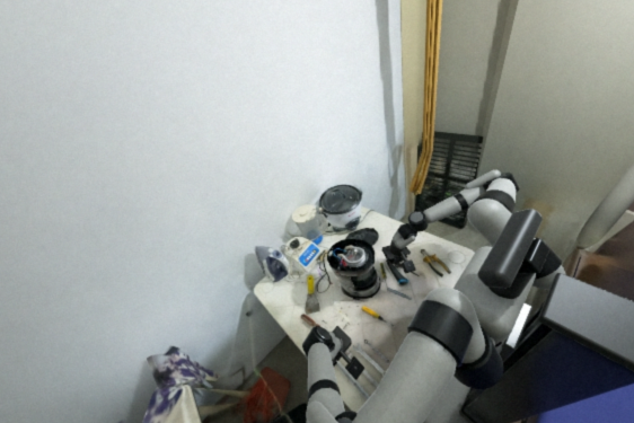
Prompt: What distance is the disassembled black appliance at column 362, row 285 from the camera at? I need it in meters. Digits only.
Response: 0.95

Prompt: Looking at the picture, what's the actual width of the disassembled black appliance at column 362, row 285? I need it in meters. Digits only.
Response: 0.17

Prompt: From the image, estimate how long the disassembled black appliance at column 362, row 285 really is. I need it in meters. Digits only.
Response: 0.28

